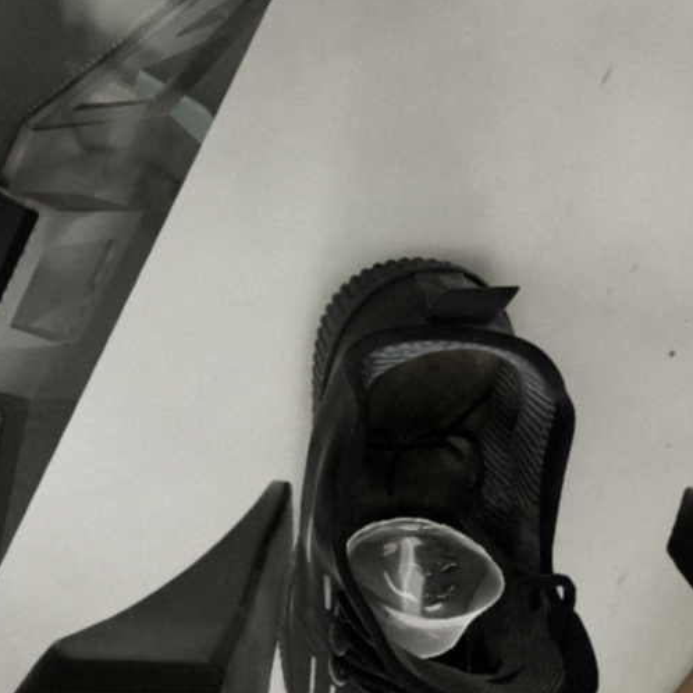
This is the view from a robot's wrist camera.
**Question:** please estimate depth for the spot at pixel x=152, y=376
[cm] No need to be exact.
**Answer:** It's 21 cm away.

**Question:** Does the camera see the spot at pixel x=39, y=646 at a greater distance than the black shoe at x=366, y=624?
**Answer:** yes

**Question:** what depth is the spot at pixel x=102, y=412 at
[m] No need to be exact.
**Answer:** It's about 0.21 m away.

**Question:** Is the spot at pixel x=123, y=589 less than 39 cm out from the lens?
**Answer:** yes

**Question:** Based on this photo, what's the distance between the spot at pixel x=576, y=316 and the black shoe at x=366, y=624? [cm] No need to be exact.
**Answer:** Close to 17 cm.

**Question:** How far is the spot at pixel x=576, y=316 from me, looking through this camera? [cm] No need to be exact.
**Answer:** 22 cm or so.

